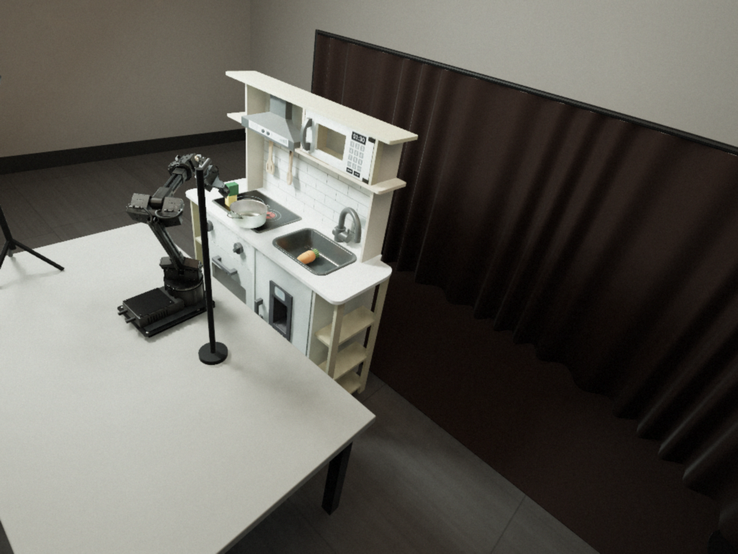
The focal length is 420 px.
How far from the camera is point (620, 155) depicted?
4.778 feet

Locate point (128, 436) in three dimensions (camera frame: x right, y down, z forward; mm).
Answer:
(-489, 323, 854)

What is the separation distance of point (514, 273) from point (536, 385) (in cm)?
48.8

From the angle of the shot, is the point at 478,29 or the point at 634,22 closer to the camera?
the point at 634,22

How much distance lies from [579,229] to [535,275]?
298 mm

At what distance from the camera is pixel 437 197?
1990 millimetres

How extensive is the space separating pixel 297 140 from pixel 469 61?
1370mm

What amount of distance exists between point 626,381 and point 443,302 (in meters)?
0.847

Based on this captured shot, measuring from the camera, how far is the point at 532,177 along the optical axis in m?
1.658

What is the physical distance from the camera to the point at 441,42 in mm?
2256

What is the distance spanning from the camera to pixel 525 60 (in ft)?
6.610

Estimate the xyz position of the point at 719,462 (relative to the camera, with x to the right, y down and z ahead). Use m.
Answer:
(1.141, 0.602, 1.367)

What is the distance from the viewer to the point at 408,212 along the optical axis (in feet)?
7.186

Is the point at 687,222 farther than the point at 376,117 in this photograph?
No

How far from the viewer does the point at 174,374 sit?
3.263 feet

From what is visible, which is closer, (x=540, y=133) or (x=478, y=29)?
(x=540, y=133)

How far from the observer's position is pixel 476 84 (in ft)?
5.537
